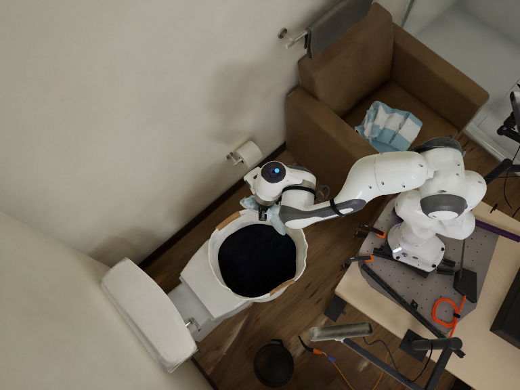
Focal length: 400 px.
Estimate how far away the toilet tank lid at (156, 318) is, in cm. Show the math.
Actual size ≈ 48.6 cm
Opposite edges: (117, 264), (186, 359)
Size in pixels = √((186 - 117)² + (359 - 264)²) = 117 px
Distance from the camera = focal length × actual size / size in pixels = 400 × 48.6 / 117 = 166.2 cm
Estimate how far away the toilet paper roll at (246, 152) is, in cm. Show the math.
Actual size ≈ 11.2 cm
Opposite edges: (242, 146), (255, 162)
Size in pixels = √((255 - 242)² + (162 - 146)²) = 21 px
Distance from the camera = focal length × actual size / size in pixels = 400 × 11.2 / 21 = 213.3 cm
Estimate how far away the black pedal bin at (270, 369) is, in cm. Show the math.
Actual size ≈ 20.3 cm
Opposite edges: (261, 347), (285, 383)
Size in pixels = √((285 - 261)² + (383 - 347)²) = 43 px
Distance from the camera = focal length × actual size / size in pixels = 400 × 20.3 / 43 = 188.8 cm
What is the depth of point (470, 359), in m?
1.510
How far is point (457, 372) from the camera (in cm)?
149.7
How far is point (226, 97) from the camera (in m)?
1.781
